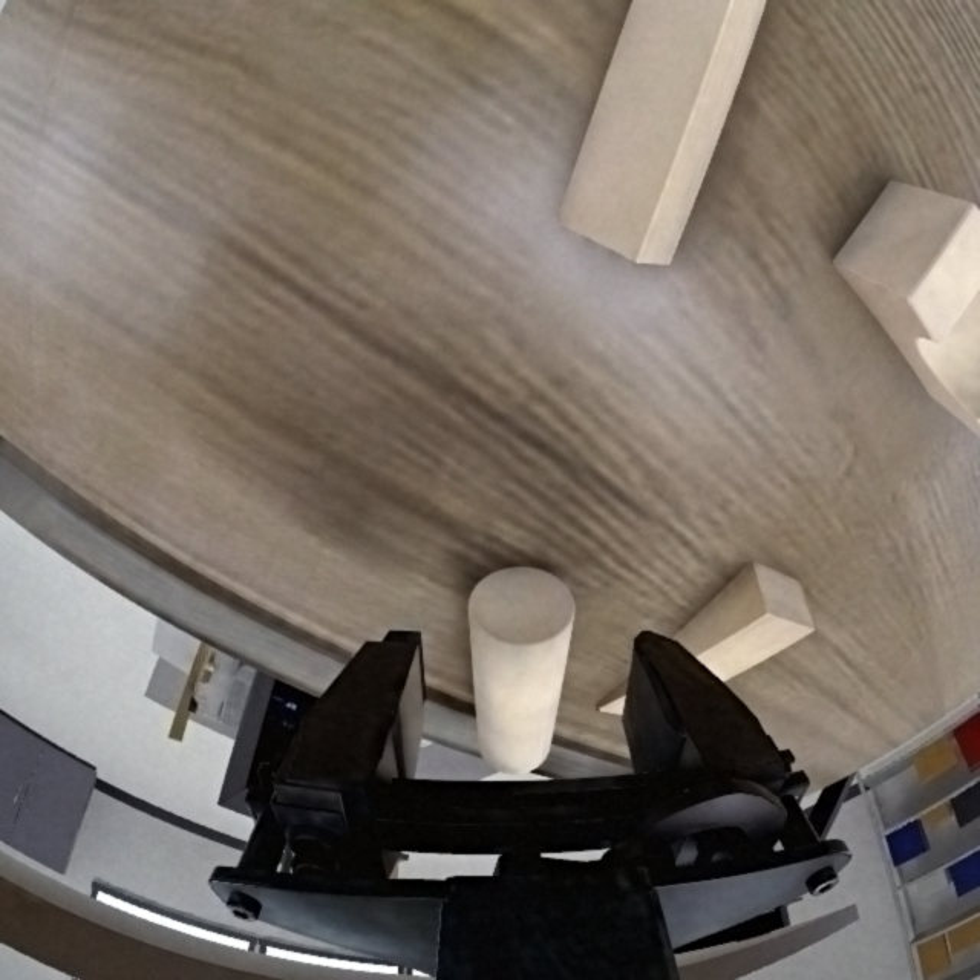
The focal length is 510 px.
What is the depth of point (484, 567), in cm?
14.9
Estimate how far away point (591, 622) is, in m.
0.17
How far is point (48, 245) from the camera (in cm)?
8.5
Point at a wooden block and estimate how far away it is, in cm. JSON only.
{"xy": [760, 623], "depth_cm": 13.9}
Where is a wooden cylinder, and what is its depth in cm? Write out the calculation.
Location: (518, 728)
Endpoints: (473, 670), (565, 670)
Span in pixels = 565 - 473 = 92 px
True span ~ 2.7 cm
Depth = focal length * true span / span in pixels = 510 * 2.7 / 92 = 15.0 cm
